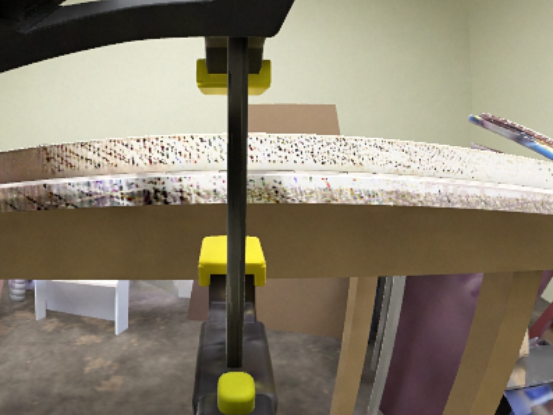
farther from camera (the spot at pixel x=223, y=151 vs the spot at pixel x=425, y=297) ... the spot at pixel x=425, y=297
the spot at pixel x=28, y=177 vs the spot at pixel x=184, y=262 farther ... the spot at pixel x=184, y=262
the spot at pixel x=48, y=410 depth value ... 41.2 inches
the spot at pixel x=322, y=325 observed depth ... 70.0 inches
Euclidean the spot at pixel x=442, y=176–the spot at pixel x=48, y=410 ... 58.4 inches
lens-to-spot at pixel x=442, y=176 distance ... 8.6 inches
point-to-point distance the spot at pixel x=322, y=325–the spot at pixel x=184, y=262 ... 62.5 inches
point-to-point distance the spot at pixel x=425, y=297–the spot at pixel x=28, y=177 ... 45.6 inches
